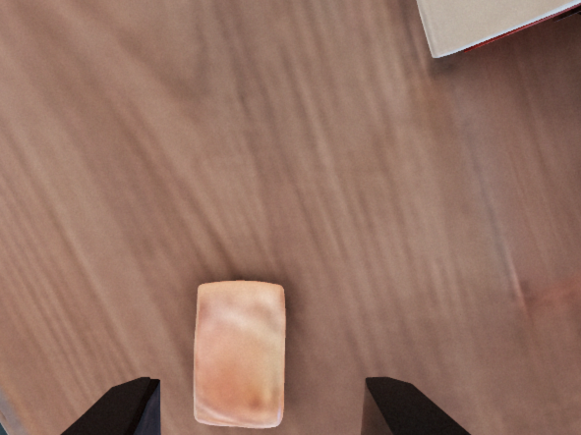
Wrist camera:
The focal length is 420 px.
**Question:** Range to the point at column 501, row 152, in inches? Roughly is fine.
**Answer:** 6 inches

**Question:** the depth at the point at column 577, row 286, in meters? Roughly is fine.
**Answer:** 0.16 meters

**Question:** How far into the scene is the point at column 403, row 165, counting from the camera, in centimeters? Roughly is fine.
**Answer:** 14 centimeters

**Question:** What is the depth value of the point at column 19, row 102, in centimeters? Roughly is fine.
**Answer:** 13 centimeters

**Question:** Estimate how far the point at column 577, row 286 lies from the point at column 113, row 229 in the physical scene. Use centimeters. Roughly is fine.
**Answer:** 16 centimeters

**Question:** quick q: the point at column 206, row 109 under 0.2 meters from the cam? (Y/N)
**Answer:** Y

